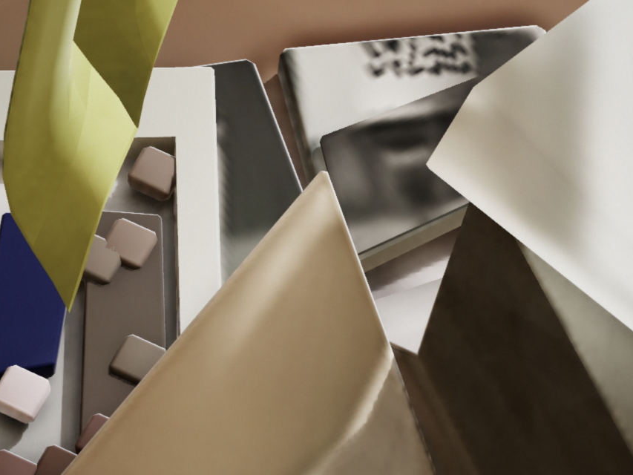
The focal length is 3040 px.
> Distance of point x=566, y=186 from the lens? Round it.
62 centimeters
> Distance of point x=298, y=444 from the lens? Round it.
72 centimeters
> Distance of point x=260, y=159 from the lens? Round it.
81 centimeters
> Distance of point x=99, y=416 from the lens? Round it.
75 centimeters
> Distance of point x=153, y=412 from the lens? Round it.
72 centimeters
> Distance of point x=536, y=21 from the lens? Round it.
87 centimeters
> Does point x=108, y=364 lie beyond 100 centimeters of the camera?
no
